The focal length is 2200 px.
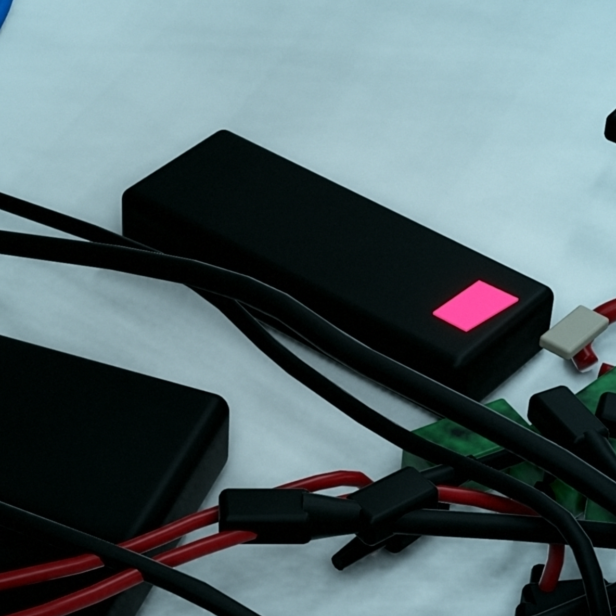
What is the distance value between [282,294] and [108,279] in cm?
8.5

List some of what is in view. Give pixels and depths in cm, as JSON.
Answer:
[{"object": "black cables", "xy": [585, 445], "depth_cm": 45.1}]

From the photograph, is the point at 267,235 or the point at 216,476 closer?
the point at 216,476

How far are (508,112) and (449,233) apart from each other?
0.194 ft

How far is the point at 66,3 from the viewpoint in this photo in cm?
62.1

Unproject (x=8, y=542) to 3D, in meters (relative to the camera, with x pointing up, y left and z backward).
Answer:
(-0.045, 0.058, -0.422)

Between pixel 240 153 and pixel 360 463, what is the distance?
9.6 cm

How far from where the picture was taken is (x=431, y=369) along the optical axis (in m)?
0.48

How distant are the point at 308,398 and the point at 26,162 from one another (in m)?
0.11

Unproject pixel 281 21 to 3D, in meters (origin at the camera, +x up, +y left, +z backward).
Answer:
(0.081, 0.007, -0.618)

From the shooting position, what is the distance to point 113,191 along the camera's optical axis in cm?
55.0

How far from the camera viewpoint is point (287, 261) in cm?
50.0

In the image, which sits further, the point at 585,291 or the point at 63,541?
the point at 585,291

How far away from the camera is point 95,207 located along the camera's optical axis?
0.54 meters

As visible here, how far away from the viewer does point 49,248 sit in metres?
0.48

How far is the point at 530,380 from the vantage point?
49.9cm

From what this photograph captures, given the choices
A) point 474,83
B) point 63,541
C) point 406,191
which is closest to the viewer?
point 63,541

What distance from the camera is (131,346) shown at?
1.648 ft
